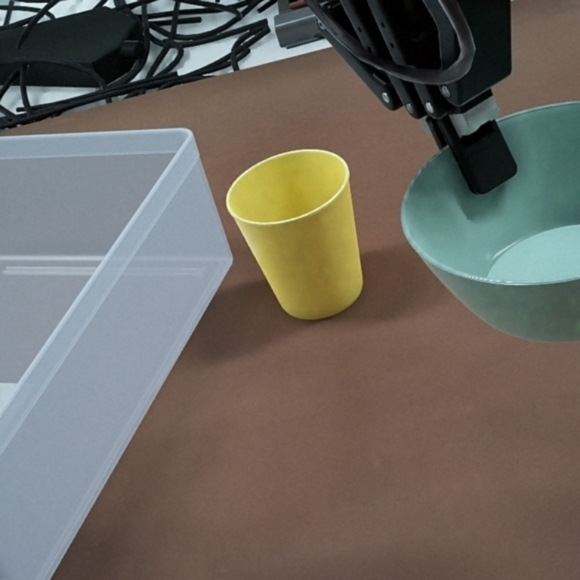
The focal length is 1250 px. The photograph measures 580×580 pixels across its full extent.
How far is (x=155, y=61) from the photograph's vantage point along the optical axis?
45.08 inches

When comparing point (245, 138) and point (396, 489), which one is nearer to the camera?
point (396, 489)

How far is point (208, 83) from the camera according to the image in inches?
42.87

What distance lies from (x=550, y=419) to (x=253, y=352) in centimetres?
20.0

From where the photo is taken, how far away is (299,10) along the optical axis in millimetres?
1110

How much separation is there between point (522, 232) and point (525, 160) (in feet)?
0.10

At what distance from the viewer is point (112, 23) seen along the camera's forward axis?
1.19 metres

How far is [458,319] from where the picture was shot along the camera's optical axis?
2.476 feet

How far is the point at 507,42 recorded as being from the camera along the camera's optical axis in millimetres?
480

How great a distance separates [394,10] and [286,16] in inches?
25.01

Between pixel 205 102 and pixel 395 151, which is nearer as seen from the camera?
pixel 395 151

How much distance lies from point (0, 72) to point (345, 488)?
0.69 metres

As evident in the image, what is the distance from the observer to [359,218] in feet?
2.84

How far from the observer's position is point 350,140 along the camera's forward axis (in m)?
0.95

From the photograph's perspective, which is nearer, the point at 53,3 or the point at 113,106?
the point at 113,106

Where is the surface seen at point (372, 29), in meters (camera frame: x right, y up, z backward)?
(0.034, 0.107, -0.512)

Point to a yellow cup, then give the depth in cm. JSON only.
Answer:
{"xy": [307, 185], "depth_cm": 80.1}

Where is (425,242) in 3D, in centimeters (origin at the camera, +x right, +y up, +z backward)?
(5.4, 1.9, -49.8)
